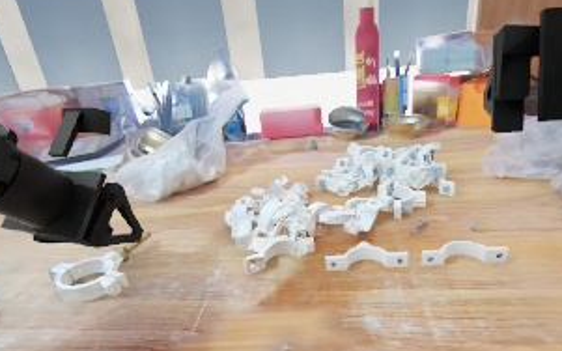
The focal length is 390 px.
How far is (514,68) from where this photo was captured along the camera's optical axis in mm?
261

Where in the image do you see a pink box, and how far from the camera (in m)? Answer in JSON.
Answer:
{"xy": [303, 116], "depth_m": 0.903}

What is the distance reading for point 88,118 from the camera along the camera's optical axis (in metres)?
0.408

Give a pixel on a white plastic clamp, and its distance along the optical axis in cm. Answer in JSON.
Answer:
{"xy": [359, 252], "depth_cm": 40.9}

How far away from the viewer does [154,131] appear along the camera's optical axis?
2.702 feet

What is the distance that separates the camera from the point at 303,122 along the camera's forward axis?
907 millimetres

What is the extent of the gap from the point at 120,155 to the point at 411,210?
24.03 inches

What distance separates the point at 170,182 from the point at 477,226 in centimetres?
45.7

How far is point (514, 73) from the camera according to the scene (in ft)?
0.855

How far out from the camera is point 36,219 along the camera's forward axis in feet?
1.170

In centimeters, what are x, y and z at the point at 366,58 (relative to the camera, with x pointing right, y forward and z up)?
(19.2, 87.0, 23.7)

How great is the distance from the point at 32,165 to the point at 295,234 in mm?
266

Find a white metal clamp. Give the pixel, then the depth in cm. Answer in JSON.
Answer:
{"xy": [92, 266], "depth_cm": 44.5}

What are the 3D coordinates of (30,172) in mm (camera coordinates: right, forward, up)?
(-205, 342, -3)

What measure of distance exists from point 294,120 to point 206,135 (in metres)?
0.227

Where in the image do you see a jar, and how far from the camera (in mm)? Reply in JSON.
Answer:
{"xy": [434, 99], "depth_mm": 862}

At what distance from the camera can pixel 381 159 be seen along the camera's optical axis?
2.035ft

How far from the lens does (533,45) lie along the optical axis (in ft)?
0.841
